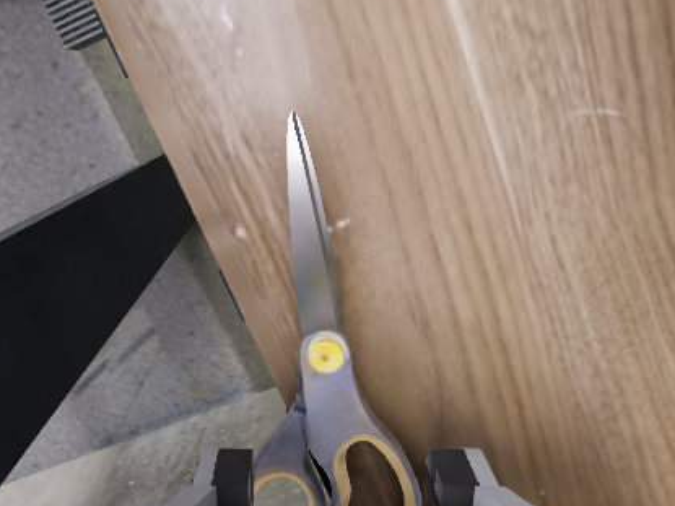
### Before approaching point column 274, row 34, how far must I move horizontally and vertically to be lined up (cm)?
2.0 centimeters left and 12.2 centimeters up

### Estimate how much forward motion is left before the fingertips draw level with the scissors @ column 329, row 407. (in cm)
5.9 centimeters

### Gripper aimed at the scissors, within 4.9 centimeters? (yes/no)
yes

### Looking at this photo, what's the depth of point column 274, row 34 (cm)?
19.1 centimeters

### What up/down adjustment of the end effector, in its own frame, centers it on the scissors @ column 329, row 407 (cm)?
2.0 centimeters down

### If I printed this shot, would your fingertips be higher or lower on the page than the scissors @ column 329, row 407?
lower

